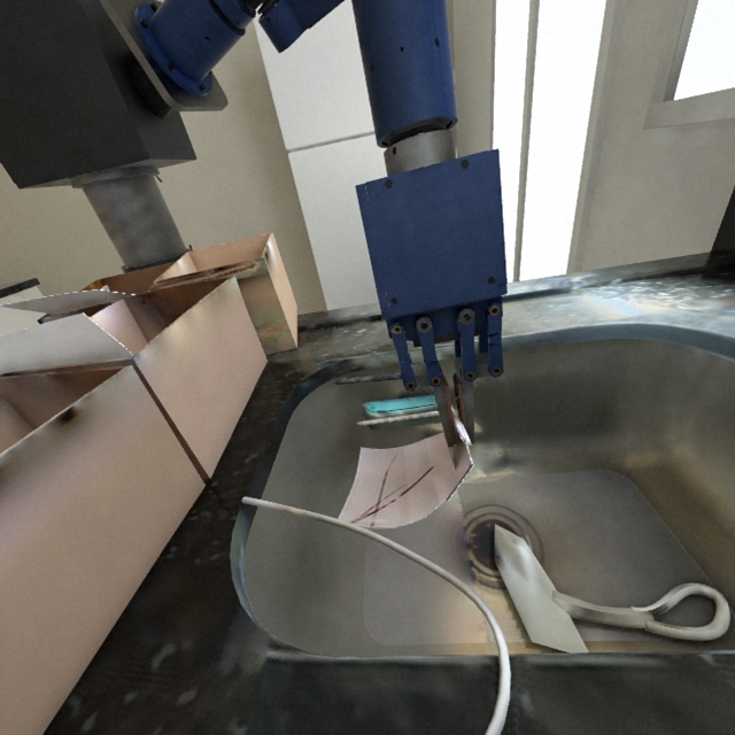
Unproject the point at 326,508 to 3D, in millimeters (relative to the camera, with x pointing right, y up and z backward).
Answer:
(-50, -174, -401)

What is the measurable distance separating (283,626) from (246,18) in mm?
807

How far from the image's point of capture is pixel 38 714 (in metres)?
0.148

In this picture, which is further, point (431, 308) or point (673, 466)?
point (673, 466)

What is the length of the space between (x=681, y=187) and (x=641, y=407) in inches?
17.58

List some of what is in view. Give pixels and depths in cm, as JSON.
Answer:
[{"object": "turquoise sponge", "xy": [431, 407], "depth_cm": 38.4}, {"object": "curled paper", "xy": [397, 489], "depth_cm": 26.6}, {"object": "white cable", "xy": [493, 623], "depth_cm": 15.3}]

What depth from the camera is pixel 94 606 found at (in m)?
0.175

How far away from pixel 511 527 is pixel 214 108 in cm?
87.0

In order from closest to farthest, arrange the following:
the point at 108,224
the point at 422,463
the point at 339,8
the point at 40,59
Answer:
the point at 422,463 → the point at 40,59 → the point at 108,224 → the point at 339,8

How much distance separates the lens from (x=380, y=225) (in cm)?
19.4

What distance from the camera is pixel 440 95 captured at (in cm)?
16.9

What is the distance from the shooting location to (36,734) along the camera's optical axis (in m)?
0.147

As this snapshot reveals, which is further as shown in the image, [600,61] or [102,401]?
[600,61]

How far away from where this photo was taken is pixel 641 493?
0.372 m

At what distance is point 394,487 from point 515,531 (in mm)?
192

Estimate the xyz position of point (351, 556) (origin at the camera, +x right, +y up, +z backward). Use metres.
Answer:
(-0.018, -0.213, -0.366)

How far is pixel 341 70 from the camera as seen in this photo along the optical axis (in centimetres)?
146.6

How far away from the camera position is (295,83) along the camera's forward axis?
58.89 inches
